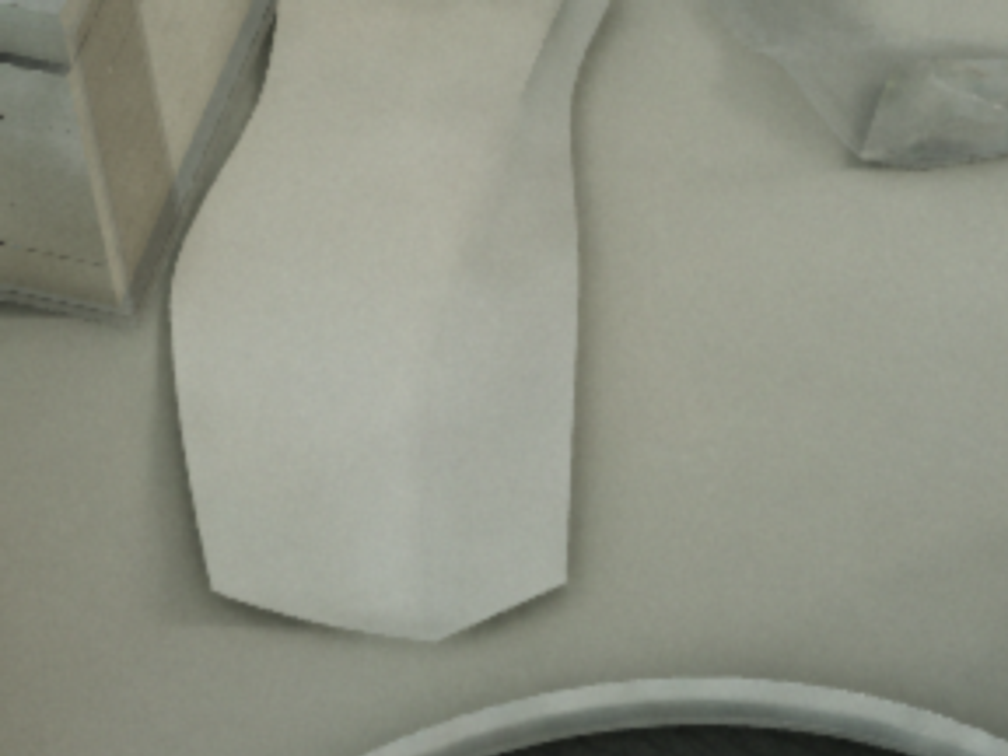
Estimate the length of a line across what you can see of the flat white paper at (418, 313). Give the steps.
Actual size ≈ 15.3 cm
Edge pixels: (171, 295), (576, 325)
Size in the image = sqrt((576 - 171)^2 + (325 - 295)^2) = 406 px
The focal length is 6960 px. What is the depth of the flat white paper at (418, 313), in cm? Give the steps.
Distance from the camera = focal length * actual size / size in the image = 6960 * 15.3 / 406 = 262.3 cm
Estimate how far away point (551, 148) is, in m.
2.596
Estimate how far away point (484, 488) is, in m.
2.511
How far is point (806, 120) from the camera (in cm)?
261.2
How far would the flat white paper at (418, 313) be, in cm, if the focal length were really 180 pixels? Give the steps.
Distance from the camera = focal length * actual size / size in the image = 180 * 15.3 / 406 = 6.8 cm
